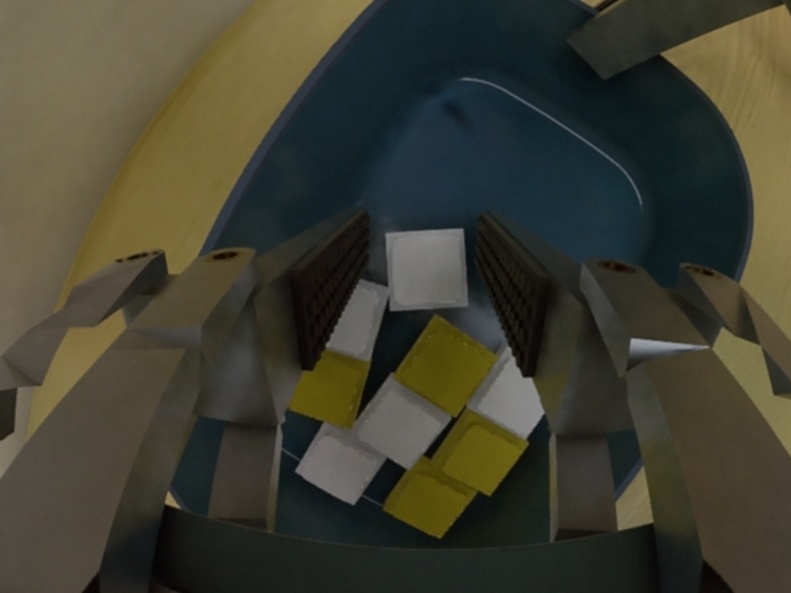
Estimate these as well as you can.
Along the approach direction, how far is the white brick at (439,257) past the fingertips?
8 mm
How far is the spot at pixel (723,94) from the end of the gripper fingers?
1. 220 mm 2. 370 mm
1.
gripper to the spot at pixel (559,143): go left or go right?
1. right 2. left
1.
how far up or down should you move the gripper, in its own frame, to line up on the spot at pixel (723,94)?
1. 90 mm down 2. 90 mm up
2.
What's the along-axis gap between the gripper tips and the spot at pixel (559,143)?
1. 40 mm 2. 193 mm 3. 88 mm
1.
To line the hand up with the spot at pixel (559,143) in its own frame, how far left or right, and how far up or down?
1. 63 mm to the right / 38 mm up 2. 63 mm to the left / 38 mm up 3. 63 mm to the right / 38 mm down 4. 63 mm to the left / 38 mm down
1.
